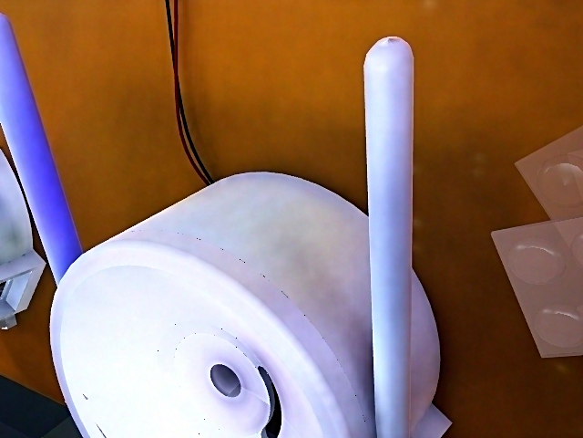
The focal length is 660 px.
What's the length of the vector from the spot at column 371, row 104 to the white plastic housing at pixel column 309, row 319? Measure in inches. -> 2.2 in.
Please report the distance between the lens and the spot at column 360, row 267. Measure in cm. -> 16.0 cm.
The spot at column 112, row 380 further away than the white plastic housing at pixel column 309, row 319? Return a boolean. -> True
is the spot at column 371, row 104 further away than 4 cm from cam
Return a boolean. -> True
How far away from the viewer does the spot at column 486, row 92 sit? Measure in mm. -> 147 mm.
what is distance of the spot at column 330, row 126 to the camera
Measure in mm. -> 172 mm.
